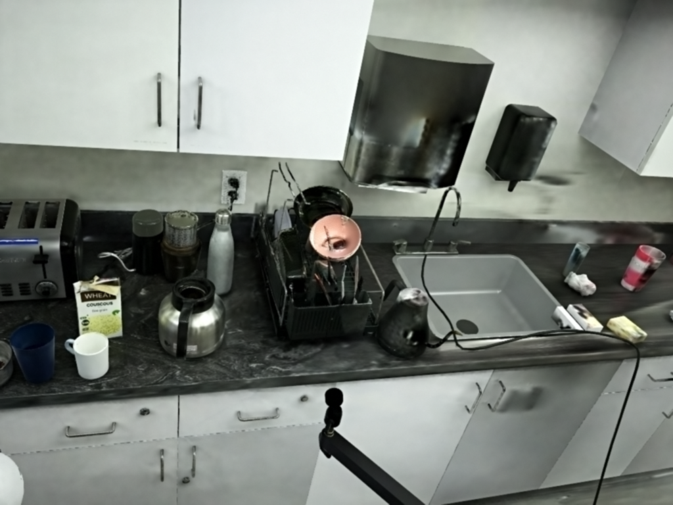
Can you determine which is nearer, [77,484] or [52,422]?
[52,422]

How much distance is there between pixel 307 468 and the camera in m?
1.609

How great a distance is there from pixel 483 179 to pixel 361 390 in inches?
35.41

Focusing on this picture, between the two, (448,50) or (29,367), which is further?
(448,50)

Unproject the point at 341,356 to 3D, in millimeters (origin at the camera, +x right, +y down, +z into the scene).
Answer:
(13, 276, 1425)

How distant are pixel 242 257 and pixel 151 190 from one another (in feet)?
1.117

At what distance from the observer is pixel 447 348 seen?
1.524m

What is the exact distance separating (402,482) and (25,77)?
5.180 ft

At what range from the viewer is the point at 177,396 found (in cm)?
129.1

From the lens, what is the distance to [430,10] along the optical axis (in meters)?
1.510

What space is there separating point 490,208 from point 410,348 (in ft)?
2.596

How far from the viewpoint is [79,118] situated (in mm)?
1133

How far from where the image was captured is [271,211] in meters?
1.761

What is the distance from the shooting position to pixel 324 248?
63.27 inches

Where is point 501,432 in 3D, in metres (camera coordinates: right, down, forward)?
(0.544, 0.593, 1.772)

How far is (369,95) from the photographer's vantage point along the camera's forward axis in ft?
4.659

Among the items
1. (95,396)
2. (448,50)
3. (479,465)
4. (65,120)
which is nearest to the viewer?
(65,120)
